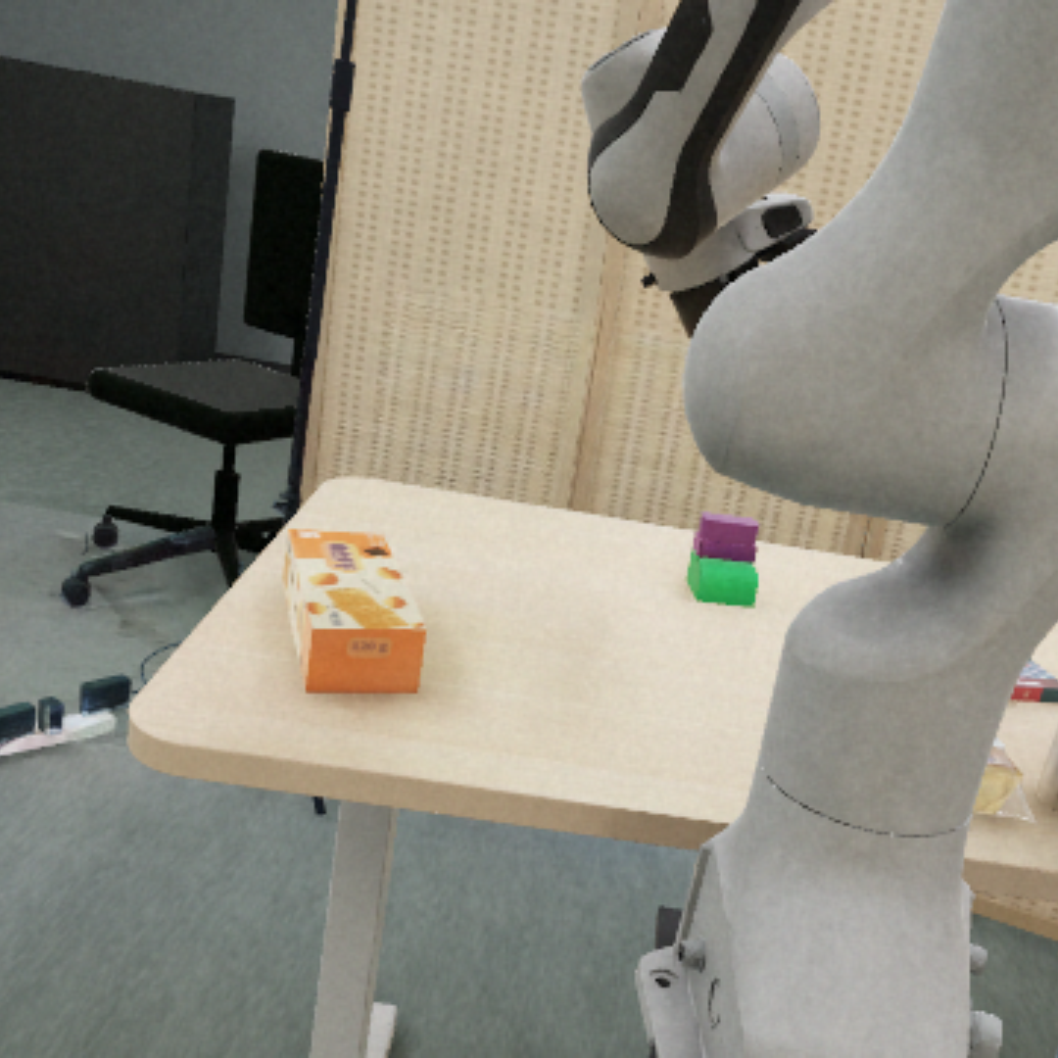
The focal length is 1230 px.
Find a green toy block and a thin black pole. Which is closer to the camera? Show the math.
Green toy block: pixel (709, 589), depth ≈ 126.1 cm
Thin black pole: pixel (318, 277), depth ≈ 189.6 cm
Compare the depths: 126.1 < 189.6
Answer: green toy block
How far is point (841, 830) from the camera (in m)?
0.58
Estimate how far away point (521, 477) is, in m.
2.11
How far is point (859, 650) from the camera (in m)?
0.56
